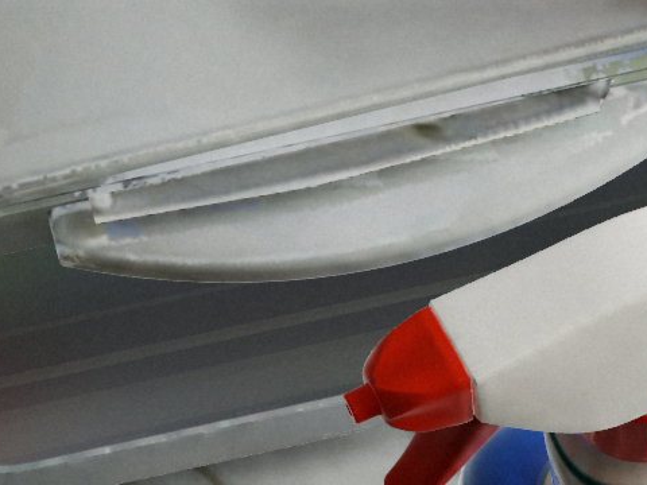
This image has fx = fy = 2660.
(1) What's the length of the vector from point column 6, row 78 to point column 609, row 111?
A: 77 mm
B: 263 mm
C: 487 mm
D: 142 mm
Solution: D
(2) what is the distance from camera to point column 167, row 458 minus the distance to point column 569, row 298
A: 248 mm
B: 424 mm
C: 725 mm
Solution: A
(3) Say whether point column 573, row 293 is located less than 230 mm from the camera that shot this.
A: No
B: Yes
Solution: A
